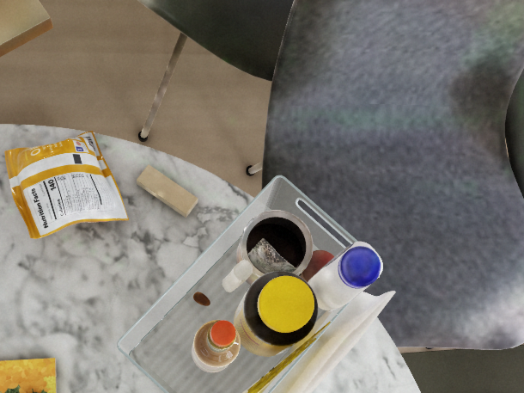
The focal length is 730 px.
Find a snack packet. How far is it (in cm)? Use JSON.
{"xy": [61, 185], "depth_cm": 80.3}
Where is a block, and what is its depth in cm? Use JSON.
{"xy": [180, 194], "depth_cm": 87.6}
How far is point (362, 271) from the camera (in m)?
0.69
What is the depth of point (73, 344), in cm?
83.7
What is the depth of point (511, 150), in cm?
129.9
